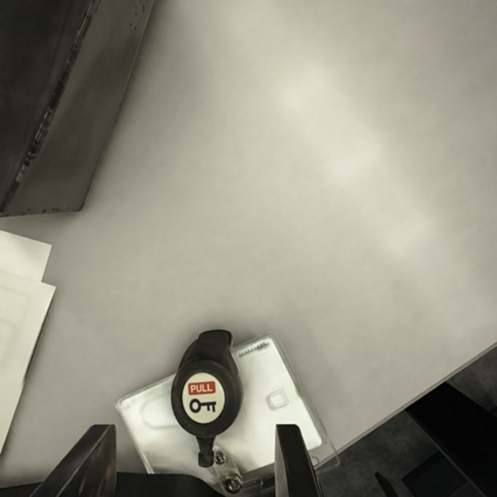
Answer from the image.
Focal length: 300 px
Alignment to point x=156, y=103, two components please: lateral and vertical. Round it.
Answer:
Left: 3 cm and up: 13 cm.
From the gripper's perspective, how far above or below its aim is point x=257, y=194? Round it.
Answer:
Up: 9 cm.
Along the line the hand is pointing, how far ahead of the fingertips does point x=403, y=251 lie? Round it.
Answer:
About 6 cm.
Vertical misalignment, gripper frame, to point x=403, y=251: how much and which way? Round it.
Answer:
Up: 6 cm.
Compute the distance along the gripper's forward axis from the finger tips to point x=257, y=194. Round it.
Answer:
About 6 cm.
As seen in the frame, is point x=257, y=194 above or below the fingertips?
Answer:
Above.
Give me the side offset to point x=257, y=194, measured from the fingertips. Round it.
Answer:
Right: 2 cm.
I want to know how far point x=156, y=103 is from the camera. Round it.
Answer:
About 15 cm.
